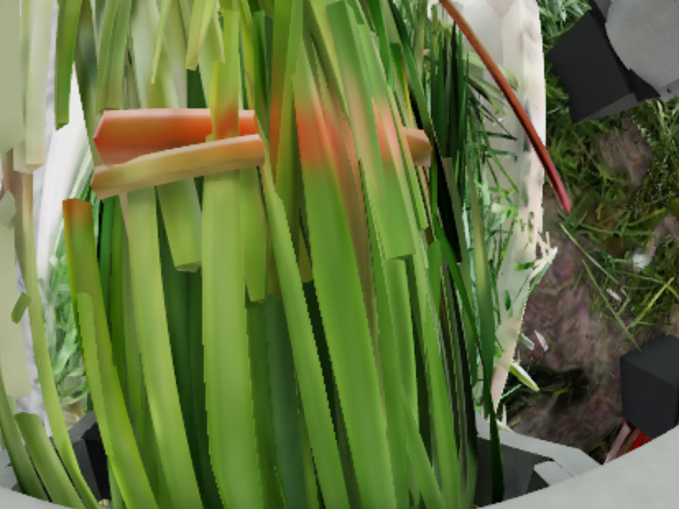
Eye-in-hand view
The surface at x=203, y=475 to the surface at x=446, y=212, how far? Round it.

Approx. 6 centimeters.

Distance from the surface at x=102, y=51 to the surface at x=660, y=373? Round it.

Approx. 77 centimeters.

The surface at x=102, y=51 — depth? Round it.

Approx. 3 centimeters.

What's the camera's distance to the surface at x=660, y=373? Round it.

Approx. 45 centimeters.

